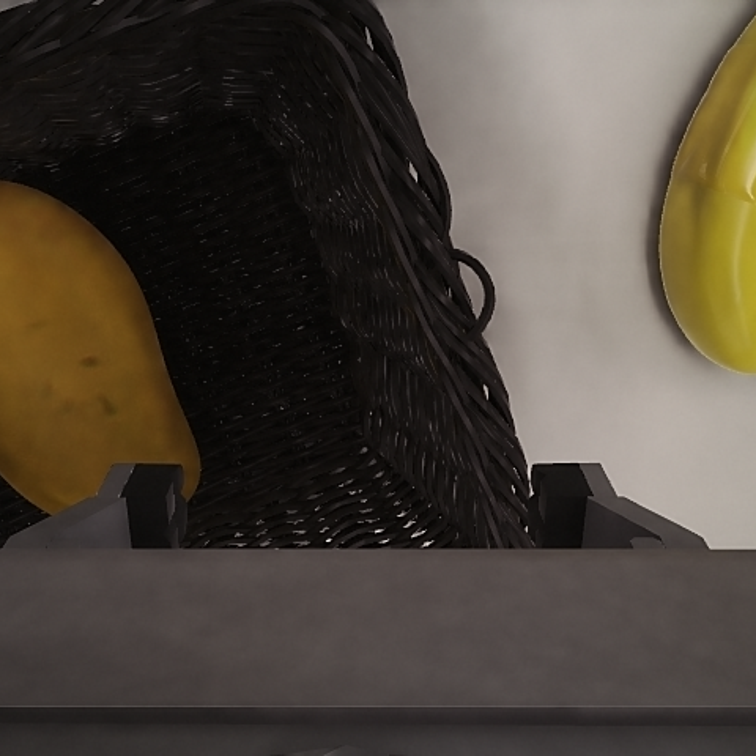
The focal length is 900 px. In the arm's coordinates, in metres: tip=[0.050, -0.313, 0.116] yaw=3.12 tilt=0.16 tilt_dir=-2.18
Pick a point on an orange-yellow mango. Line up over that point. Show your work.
Orange-yellow mango: at (2, 260)
Going straight down, the gripper lands at: (331, 362)
Error right in the image: about -0.090 m
Error up in the image: about 0.044 m
Image right, in the arm's axes = (cos(yaw), sin(yaw)) = (cos(3.12), sin(3.12)) = (-1.000, 0.022)
Image up, in the arm's axes = (-sin(yaw), cos(yaw)) = (-0.022, -1.000)
Move = error right * image right + error up * image up = -0.090 * (-1.000, 0.022) + 0.044 * (-0.022, -1.000) = (0.089, -0.046) m
New position = tip + move = (0.050, -0.313) + (0.089, -0.046) = (0.139, -0.359) m
Distance to move = sqrt(0.089^2 + (-0.046)^2) = 0.100 m
Lined up to begin with (within 0.02 m)? 0.100 >= 0.02, so no
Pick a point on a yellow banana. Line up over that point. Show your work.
Yellow banana: at (715, 159)
Going straight down, the gripper lands at: (331, 362)
Error right in the image: about 0.122 m
Error up in the image: about 0.069 m
Image right, in the arm's axes = (cos(yaw), sin(yaw)) = (cos(3.12), sin(3.12)) = (-1.000, 0.022)
Image up, in the arm's axes = (-sin(yaw), cos(yaw)) = (-0.022, -1.000)
Move = error right * image right + error up * image up = 0.122 * (-1.000, 0.022) + 0.069 * (-0.022, -1.000) = (-0.124, -0.066) m
New position = tip + move = (0.050, -0.313) + (-0.124, -0.066) = (-0.074, -0.379) m
Distance to move = sqrt((-0.124)^2 + (-0.066)^2) = 0.140 m
Lined up to begin with (within 0.02 m)? 0.140 >= 0.02, so no
